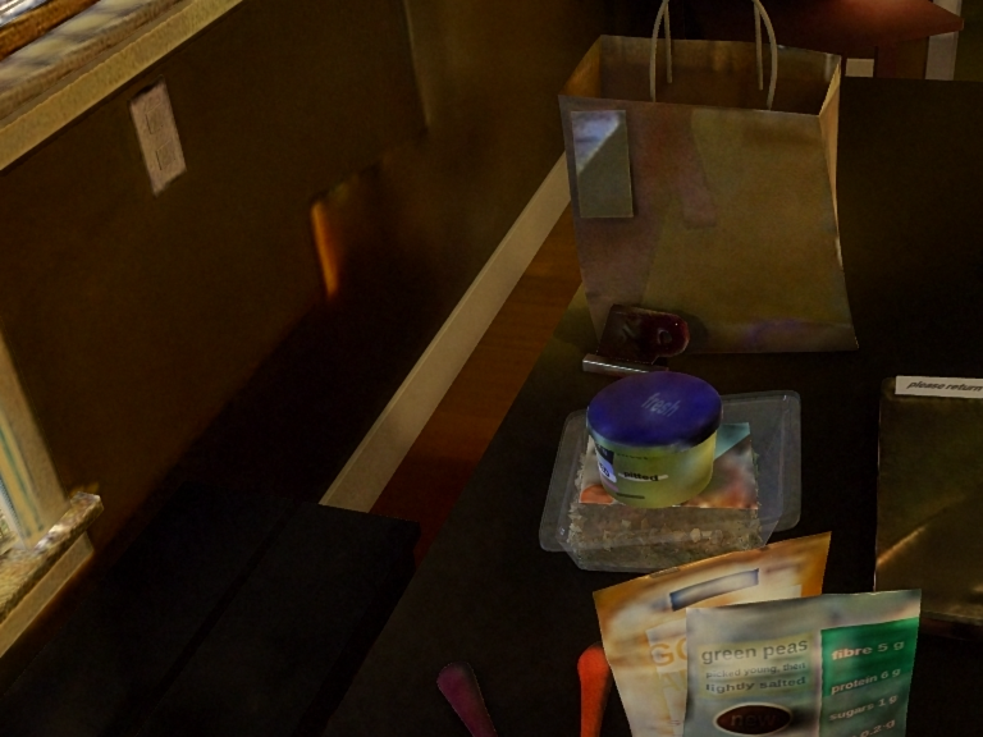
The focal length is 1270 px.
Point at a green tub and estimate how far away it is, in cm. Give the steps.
Position in the image: (672, 420)
Edge pixels: (586, 413), (723, 413)
Apparent size = 723 - 586 = 137 px
Real size: about 9.7 cm
Distance = focal length * real size / apparent size = 1270 * 9.7 / 137 = 89.9 cm
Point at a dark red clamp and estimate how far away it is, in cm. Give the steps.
Position in the image: (626, 335)
Edge pixels: (601, 337), (682, 352)
Apparent size = sqrt((682 - 601)^2 + (352 - 337)^2) = 82 px
Real size: about 7.5 cm
Distance = focal length * real size / apparent size = 1270 * 7.5 / 82 = 116.2 cm
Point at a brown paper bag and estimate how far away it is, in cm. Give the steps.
Position in the image: (736, 225)
Edge pixels: (697, 39), (716, 353)
Apparent size = sqrt((716 - 697)^2 + (353 - 39)^2) = 315 px
Real size: about 28.0 cm
Distance = focal length * real size / apparent size = 1270 * 28.0 / 315 = 112.9 cm
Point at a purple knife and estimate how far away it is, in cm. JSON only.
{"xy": [471, 703], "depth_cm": 85.9}
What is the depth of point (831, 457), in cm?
103.7
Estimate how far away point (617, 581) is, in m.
0.946
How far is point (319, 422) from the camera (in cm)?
201.3
